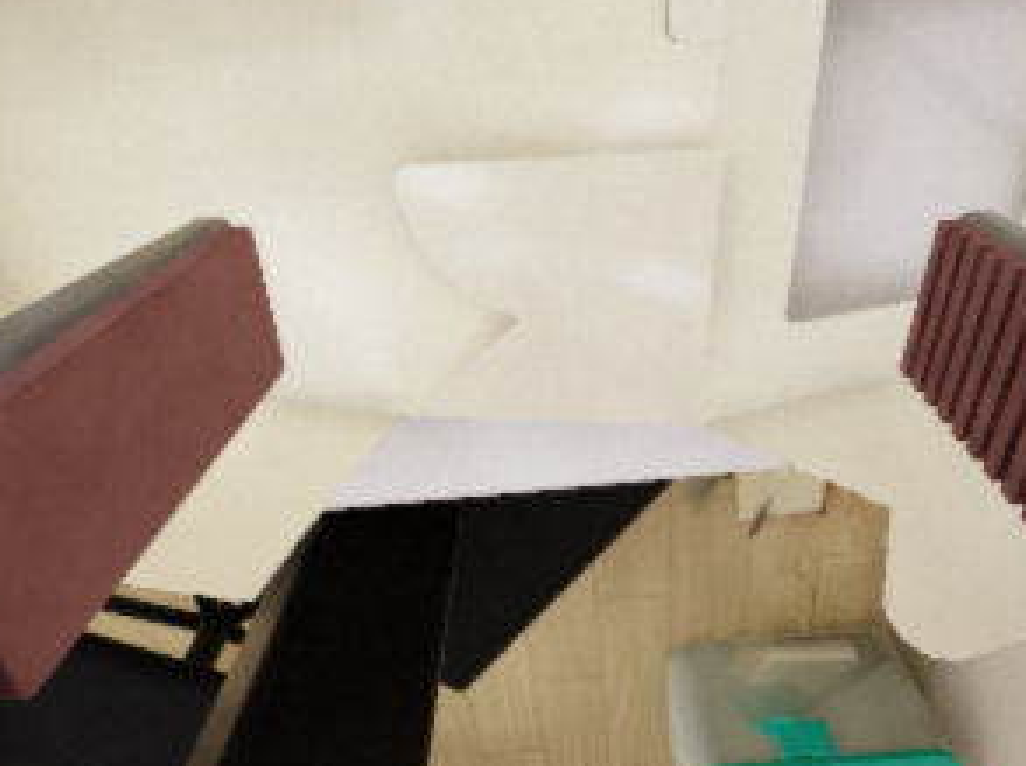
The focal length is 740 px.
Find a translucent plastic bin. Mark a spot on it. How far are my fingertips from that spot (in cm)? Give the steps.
Where the fingertips would meet: pixel (588, 263), depth: about 10.6 cm
Translucent plastic bin: pixel (849, 669), depth: about 142.1 cm
Ahead = object depth - fingertip depth = 142.1 - 10.6 = 131.5 cm
Right of the fingertips: about 55.3 cm
Down from the fingertips: about 39.3 cm
Straight-line distance = sqrt(ahead^2 + right^2 + down^2) = sqrt(131.5^2 + 55.3^2 + 39.3^2) = 148.0 cm
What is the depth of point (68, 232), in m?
0.206
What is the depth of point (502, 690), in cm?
158.3
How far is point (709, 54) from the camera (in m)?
0.158
